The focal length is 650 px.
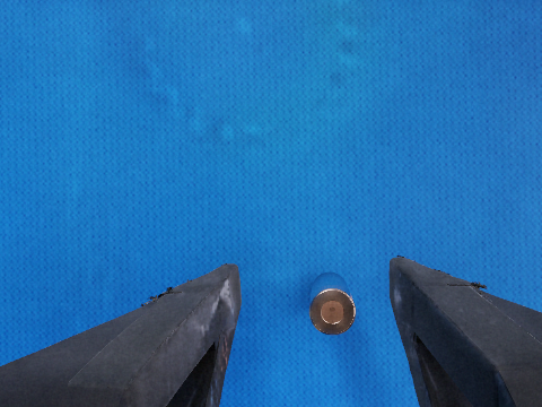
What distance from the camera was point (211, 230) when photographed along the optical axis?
0.218 metres

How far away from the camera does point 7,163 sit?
0.734ft

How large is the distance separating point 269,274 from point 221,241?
0.019 metres

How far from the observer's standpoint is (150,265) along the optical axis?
0.220 meters

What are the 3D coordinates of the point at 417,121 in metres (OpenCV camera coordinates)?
(0.049, -0.027, 0.213)

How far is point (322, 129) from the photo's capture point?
21.6 centimetres

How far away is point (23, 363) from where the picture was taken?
0.100 m

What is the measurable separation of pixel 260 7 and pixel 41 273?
116 millimetres

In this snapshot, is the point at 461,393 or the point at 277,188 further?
the point at 277,188

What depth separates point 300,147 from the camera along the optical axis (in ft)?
0.709

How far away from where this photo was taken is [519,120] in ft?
0.691

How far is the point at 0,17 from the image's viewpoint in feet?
0.736

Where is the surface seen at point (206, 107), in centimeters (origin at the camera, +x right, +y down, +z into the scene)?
(-2.2, -3.2, 21.9)

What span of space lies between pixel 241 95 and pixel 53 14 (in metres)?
0.070

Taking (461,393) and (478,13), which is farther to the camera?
(478,13)

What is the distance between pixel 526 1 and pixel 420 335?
0.442 feet

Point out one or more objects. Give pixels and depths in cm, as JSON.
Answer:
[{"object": "metal shaft", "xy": [330, 304], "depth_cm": 16.6}]
